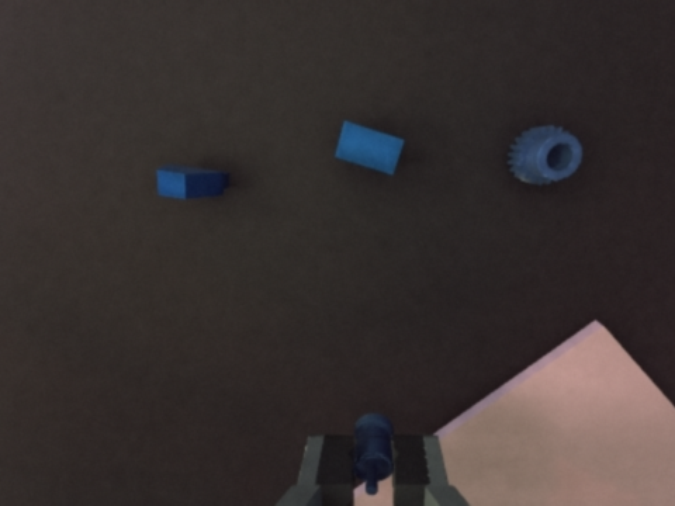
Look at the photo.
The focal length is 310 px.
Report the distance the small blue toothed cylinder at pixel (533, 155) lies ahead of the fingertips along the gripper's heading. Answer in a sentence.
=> Projected onto the approach axis, the distance from the fingertips to the small blue toothed cylinder at pixel (533, 155) comes to 44 millimetres.
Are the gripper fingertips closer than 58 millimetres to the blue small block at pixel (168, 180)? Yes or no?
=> no
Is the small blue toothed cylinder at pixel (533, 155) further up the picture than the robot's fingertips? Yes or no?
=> Yes.
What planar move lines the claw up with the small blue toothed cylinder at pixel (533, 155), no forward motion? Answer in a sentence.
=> Lining up the fingers on the small blue toothed cylinder at pixel (533, 155) means moving them 59 millimetres to the right and 91 millimetres up.
